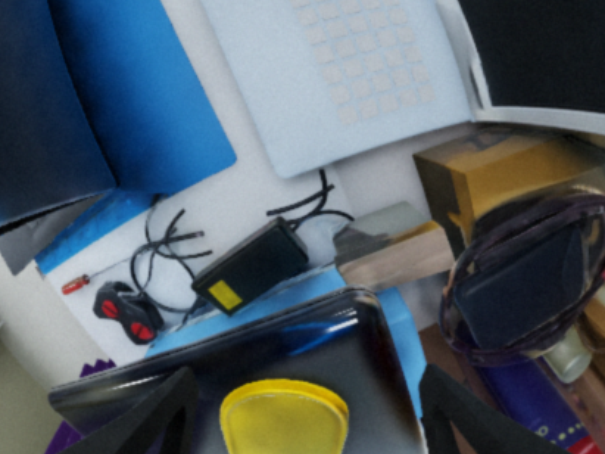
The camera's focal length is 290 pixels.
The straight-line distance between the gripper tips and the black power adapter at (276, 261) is 0.171 m.
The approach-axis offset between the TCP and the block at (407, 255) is 0.112 m.
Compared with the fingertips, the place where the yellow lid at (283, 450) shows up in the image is lower.
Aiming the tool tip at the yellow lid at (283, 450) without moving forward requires 0.018 m left and 0.128 m down.
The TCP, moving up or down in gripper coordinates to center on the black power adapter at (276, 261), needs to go 0.038 m down.
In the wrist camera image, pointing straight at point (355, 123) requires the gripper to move up.
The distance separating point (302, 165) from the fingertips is 0.190 m.
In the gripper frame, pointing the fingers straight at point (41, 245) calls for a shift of 0.321 m left and 0.014 m down.
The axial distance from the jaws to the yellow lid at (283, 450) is 0.031 m.
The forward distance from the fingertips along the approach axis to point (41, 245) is 0.165 m.
